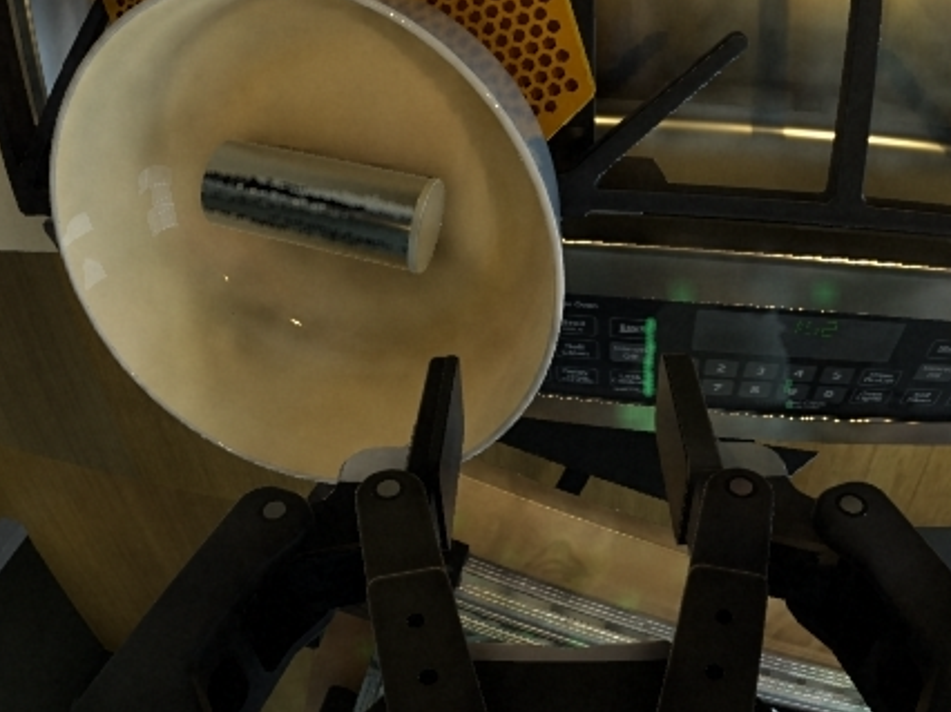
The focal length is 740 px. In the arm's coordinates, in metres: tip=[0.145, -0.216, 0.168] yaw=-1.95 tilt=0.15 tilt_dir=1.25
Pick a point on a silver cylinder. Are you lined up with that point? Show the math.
Silver cylinder: pixel (327, 222)
Where the gripper would land: (603, 191)
Error right in the image ≈ -0.086 m
Error up in the image ≈ 0.002 m
Image right, in the arm's axes = (cos(yaw), sin(yaw)) = (cos(-1.95), sin(-1.95)) = (-0.370, -0.929)
Image up, in the arm's axes = (-sin(yaw), cos(yaw)) = (0.929, -0.370)
Move = error right × image right + error up × image up = -0.086 × (-0.370, -0.929) + 0.002 × (0.929, -0.370) = (0.034, 0.079) m
Target = tip + move = (0.145, -0.216) + (0.034, 0.079) = (0.179, -0.137) m
Length of the move = √(0.034² + 0.079²) = 0.086 m
Lined up (within 0.02 m)? 0.086 ≥ 0.02, so no
